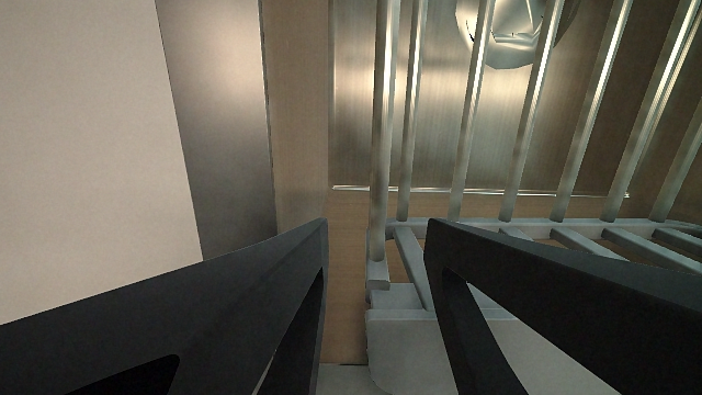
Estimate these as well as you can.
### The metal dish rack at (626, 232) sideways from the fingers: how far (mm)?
Close to 142 mm to the right.

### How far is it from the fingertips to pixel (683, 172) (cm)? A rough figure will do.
My estimate: 18 cm.

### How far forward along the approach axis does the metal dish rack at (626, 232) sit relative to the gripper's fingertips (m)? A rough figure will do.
Approximately 0.05 m.

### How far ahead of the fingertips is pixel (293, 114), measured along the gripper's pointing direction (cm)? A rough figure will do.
Approximately 3 cm.

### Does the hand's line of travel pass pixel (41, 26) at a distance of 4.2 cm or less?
No.

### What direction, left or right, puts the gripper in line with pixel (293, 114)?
Pretty sure it's left.

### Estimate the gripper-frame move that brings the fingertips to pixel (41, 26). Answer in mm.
It's 79 mm to the left, 53 mm up and 6 mm forward.

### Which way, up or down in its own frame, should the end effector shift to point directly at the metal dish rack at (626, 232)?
It's down in the gripper's frame.

